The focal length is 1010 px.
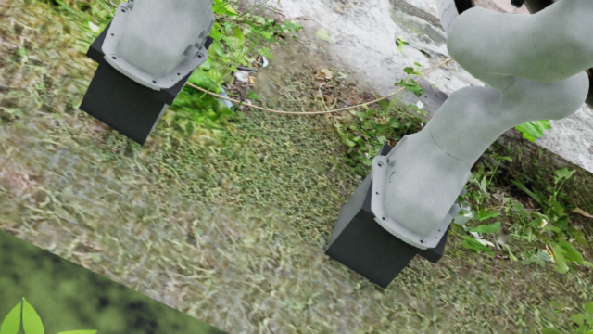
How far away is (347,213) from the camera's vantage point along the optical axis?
198.6 centimetres

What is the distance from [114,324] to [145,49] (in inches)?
18.32

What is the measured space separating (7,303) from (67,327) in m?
0.100

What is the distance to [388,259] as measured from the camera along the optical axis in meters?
1.949

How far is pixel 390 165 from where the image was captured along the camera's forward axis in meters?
1.864

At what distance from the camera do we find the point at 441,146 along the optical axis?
70.15 inches

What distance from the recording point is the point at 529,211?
2291mm

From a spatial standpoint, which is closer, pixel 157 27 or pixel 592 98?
pixel 157 27

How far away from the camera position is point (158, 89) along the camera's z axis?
1.759 metres

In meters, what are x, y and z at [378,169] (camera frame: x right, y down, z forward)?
(0.152, 0.004, 1.882)

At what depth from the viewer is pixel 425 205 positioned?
70.24 inches

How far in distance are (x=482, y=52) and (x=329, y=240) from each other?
0.555 meters

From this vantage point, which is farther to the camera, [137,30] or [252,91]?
[252,91]

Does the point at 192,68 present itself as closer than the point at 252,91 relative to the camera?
Yes

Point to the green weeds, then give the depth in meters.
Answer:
[483, 178], 2.340 meters

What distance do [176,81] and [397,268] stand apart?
56.1 centimetres

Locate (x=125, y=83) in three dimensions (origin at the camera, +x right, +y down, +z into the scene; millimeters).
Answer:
(-315, -154, 1867)

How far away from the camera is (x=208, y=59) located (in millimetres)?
2083
